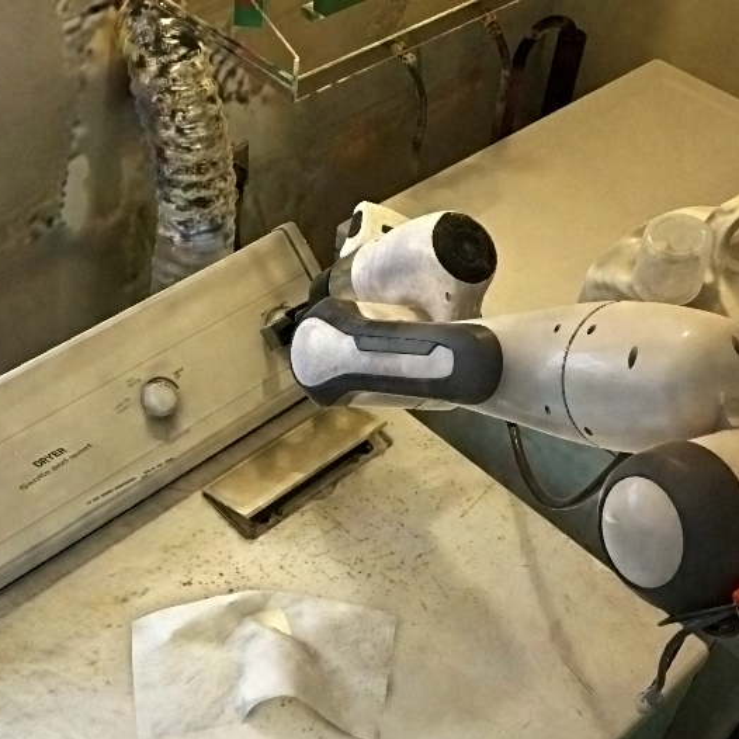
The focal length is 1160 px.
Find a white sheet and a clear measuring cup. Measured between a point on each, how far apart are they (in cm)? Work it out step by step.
White sheet: at (340, 652), depth: about 116.3 cm
Clear measuring cup: at (656, 266), depth: about 108.2 cm
Difference across the image: about 47.4 cm
Depth difference = 116.3 - 108.2 = 8.1 cm
Straight-line distance = sqrt(difference across the image^2 + depth difference^2) = sqrt(47.4^2 + 8.1^2) = 48.1 cm
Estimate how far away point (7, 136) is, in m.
1.403
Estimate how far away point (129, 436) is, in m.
1.253
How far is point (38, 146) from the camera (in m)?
1.444
